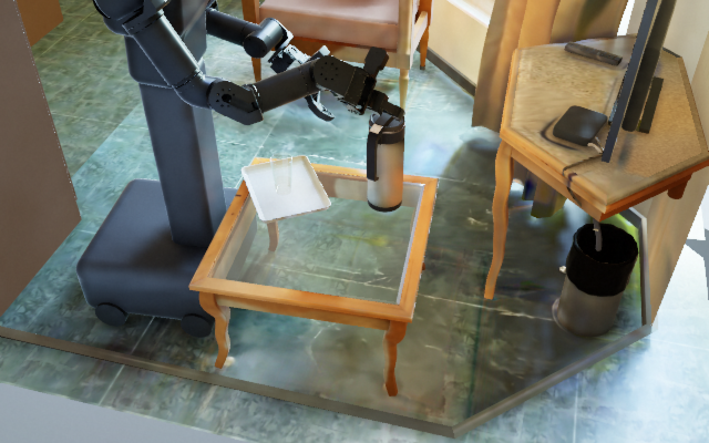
Input: For this image, determine the depth of the clear drinking cup at pixel [285, 173]. Reply in plain English.
Output: Its depth is about 227 centimetres.
Input: For this image, determine the depth of pixel [450, 100]. Reply in plain English.
Output: Its depth is about 346 centimetres.
Input: For this image, determine the depth of the black flat-screen tv at pixel [634, 100]. Reply in plain English.
Output: Its depth is about 190 centimetres.
Input: For this image, determine the depth of the steel pitcher at pixel [382, 153]. Reply in plain English.
Output: Its depth is about 214 centimetres.
